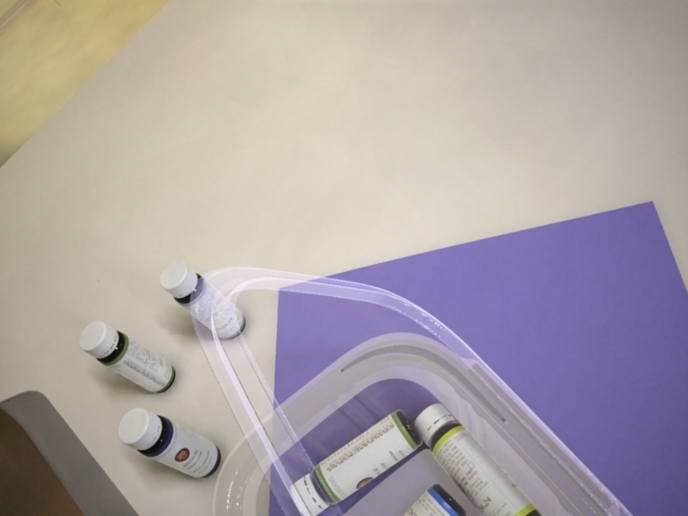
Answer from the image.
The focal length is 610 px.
Is pixel [369, 251] less than 700 millimetres away from where the picture was taken?
=> yes
Would you say pixel [561, 100] is behind the dark banded bottle at [177, 439], depth-wise, from the camera's view?
=> yes
Kindly provide the distance between the olive banded bottle at [127, 358] and the dark banded bottle at [177, 439]. I need it in mm. Use a full sentence.
=> The distance of the olive banded bottle at [127, 358] from the dark banded bottle at [177, 439] is about 77 millimetres.
ok so the olive banded bottle at [127, 358] and pixel [150, 417], which one is further away from the camera in this shot
Use a full sentence.
=> Given the olive banded bottle at [127, 358] and pixel [150, 417], the farther one from the lens is the olive banded bottle at [127, 358].
What distance separates pixel [561, 100] from pixel [369, 251]? I need it in mm. Use a full sentence.
=> A string stretched from pixel [561, 100] to pixel [369, 251] would measure 183 millimetres.
